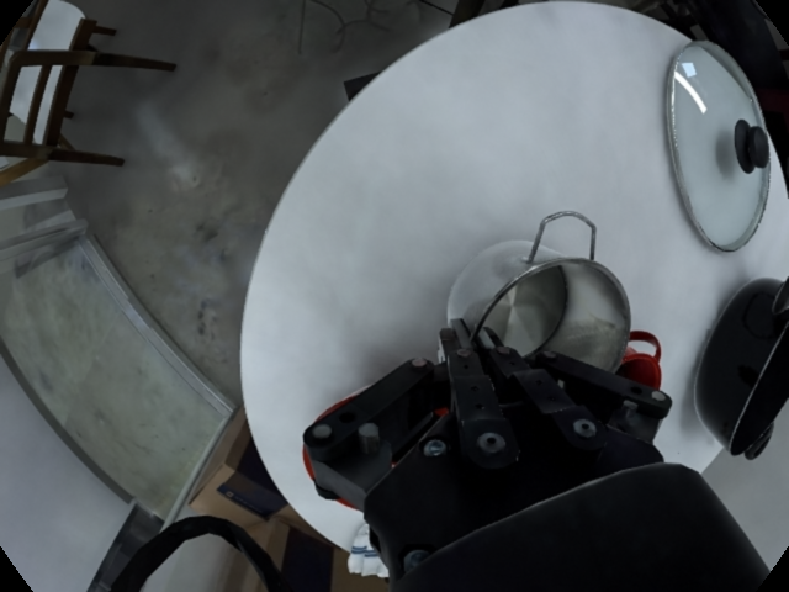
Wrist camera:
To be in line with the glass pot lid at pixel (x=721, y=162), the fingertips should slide 29 cm to the right.
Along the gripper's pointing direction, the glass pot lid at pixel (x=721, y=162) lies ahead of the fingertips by 6 cm.
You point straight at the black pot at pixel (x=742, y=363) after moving 36 cm to the right and 6 cm down.
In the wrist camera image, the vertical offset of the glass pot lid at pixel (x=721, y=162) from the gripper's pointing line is 14 cm up.
